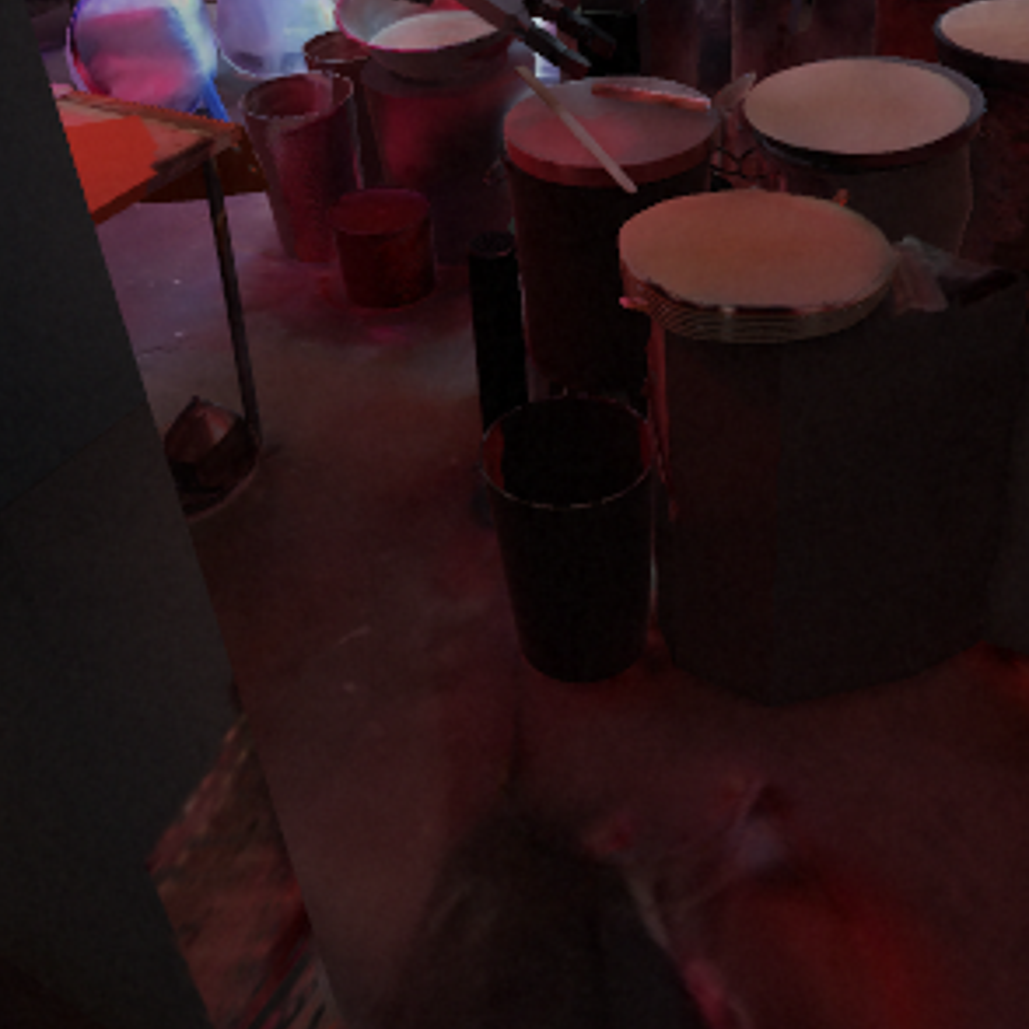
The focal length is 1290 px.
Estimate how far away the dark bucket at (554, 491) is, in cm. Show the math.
True size ≈ 50.4 cm
Edge pixels: (567, 395), (567, 681)
Apparent size = 681 - 395 = 286 px
Distance = focal length · true size / apparent size = 1290 · 50.4 / 286 = 227.3 cm
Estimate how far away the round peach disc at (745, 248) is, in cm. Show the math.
True size ≈ 37.5 cm
Edge pixels: (627, 248), (885, 248)
Apparent size = 885 - 627 = 258 px
Distance = focal length · true size / apparent size = 1290 · 37.5 / 258 = 187.5 cm
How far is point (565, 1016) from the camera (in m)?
1.78
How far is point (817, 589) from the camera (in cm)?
206.1
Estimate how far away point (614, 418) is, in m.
2.25
